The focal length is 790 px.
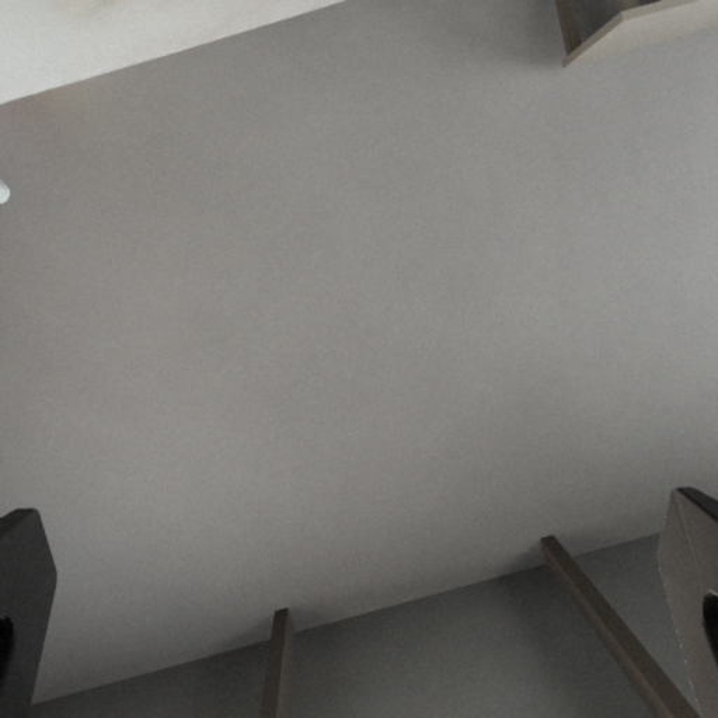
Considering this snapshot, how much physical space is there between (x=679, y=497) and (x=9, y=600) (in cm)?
9.0

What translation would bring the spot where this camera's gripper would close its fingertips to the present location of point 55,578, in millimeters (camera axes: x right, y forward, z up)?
(-44, 2, -8)

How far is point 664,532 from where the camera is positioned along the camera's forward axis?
4.53 inches

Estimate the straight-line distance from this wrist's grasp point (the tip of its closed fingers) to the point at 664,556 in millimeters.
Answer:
45

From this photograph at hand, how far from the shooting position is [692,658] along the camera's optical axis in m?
0.107

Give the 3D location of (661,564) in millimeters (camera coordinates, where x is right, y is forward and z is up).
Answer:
(44, 117, -30)

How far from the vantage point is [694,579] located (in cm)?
10.5

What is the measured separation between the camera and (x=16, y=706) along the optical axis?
10.3 centimetres

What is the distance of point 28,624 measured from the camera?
10.7 centimetres

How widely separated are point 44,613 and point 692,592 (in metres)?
0.089

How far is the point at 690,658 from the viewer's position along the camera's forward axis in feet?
0.351

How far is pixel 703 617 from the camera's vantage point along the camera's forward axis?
10.3 centimetres

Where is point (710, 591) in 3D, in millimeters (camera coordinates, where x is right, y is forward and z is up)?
(45, 101, -29)

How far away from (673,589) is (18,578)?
3.52 inches

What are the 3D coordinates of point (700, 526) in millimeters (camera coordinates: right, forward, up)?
(44, 103, -22)

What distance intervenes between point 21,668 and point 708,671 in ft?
0.293

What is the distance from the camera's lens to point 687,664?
0.108 meters

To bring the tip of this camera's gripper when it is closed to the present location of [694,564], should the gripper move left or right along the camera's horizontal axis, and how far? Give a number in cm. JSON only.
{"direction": "right", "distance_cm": 4.5}

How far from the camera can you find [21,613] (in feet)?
0.344
